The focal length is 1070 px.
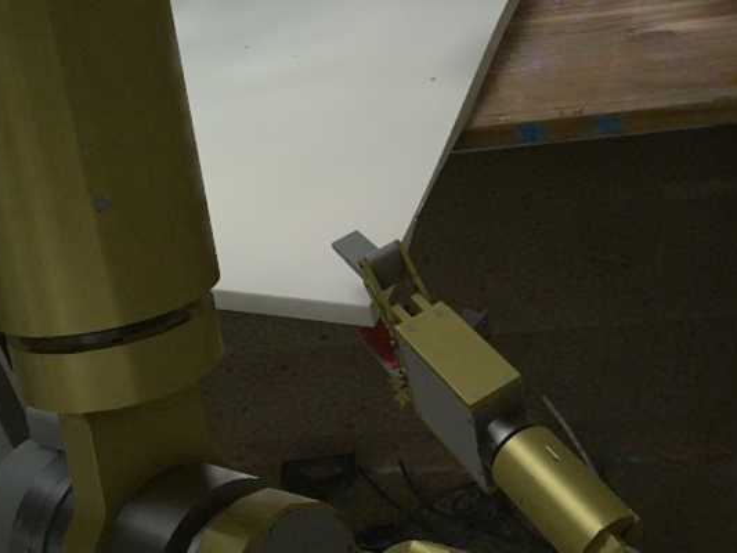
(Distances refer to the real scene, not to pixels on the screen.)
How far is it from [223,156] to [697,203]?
1.584 m

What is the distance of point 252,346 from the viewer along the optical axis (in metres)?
2.204

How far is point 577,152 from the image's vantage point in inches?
102.50

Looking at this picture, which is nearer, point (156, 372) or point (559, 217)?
point (156, 372)

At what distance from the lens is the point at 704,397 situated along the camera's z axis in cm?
187.9

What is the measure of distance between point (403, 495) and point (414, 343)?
3.748ft

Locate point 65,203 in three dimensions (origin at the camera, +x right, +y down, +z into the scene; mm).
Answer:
(-94, -22, 328)

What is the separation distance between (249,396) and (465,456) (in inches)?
54.71

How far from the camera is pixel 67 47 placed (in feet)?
1.039

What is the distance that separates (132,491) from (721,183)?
2.214m

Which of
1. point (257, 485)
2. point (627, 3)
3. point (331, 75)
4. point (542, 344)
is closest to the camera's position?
point (257, 485)

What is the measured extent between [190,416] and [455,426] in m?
0.338

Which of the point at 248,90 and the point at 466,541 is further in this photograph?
the point at 466,541

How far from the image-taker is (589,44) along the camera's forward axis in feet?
3.637

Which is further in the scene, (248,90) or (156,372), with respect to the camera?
(248,90)

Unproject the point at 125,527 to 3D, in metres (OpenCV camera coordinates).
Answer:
(-0.086, 0.089, 0.376)

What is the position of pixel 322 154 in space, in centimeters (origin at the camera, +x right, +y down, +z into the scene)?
(-4.3, -11.4, 99.3)

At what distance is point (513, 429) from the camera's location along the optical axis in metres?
0.676

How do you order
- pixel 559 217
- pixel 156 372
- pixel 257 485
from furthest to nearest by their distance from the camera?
pixel 559 217, pixel 257 485, pixel 156 372

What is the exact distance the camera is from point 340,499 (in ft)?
5.989

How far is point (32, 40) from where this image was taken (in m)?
0.314

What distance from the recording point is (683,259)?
220.1 centimetres

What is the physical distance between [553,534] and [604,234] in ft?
5.744
